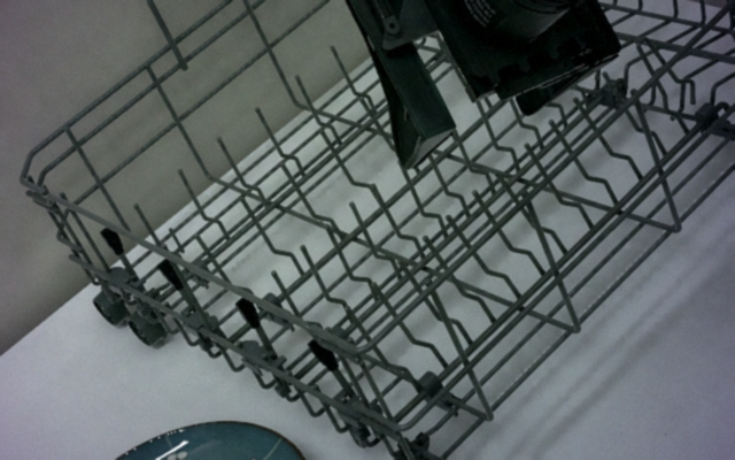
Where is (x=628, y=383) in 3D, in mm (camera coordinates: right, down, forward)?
(176, 103, 1052)

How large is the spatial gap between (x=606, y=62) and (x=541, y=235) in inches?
5.70

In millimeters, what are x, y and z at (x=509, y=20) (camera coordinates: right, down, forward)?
(73, -108, 803)

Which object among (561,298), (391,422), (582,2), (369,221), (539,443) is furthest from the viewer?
(369,221)

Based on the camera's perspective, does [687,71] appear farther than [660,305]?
Yes

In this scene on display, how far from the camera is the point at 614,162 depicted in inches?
48.81

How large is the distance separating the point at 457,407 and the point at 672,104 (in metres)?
0.375

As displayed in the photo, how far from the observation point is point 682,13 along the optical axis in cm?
136.6

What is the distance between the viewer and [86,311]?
1.345m

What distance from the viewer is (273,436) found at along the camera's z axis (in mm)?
1096

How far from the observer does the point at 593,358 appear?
1082mm

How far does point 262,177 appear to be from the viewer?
1341 millimetres

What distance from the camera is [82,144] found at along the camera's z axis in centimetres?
128.2

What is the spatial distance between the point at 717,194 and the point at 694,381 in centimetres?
19.0

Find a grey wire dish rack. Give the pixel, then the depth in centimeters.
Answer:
(105, 303), 129.3 centimeters

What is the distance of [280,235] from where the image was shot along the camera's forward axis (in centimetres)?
132.8

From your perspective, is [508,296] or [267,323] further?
[267,323]

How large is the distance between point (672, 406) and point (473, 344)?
0.455ft
